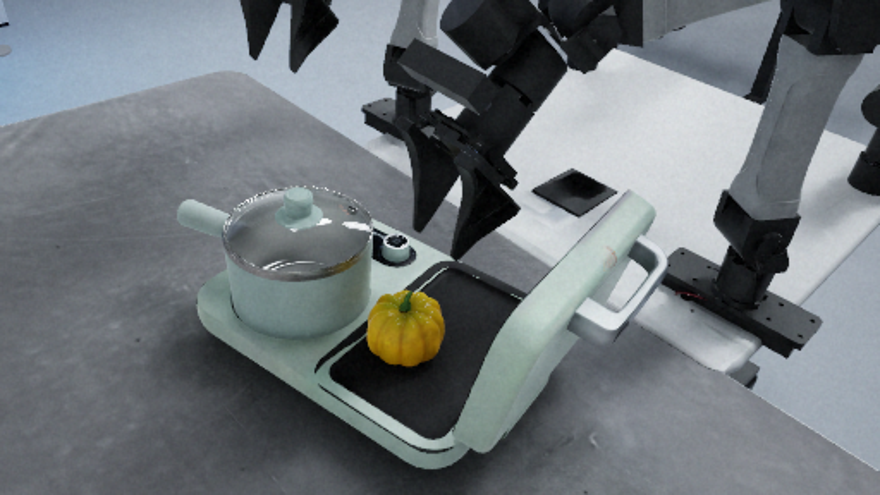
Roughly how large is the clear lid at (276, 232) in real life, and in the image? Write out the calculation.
Actual span ~ 15.5 cm
Edges: (223, 232), (372, 232)
Span in the image = 372 - 223 = 149 px
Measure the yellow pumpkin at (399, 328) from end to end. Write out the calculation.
Actual span ~ 7.9 cm
Edges: (367, 328), (445, 328)
Span in the image = 445 - 367 = 78 px
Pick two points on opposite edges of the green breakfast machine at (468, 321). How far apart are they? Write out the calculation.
Actual span ~ 38.5 cm
Edges: (289, 384), (664, 253)
Span in the image = sqrt((664 - 289)**2 + (384 - 253)**2) = 397 px
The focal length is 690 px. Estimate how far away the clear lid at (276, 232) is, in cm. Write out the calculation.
Depth = focal length * actual span / span in the image = 690 * 15.5 / 149 = 71.8 cm
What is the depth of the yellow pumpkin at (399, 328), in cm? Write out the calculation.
Depth = focal length * actual span / span in the image = 690 * 7.9 / 78 = 69.9 cm
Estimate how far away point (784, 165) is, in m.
0.747
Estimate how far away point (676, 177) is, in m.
1.150
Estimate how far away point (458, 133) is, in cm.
59.8
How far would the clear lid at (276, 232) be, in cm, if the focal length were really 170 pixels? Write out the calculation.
Depth = focal length * actual span / span in the image = 170 * 15.5 / 149 = 17.7 cm
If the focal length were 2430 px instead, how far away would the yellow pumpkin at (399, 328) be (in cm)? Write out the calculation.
Depth = focal length * actual span / span in the image = 2430 * 7.9 / 78 = 246.1 cm
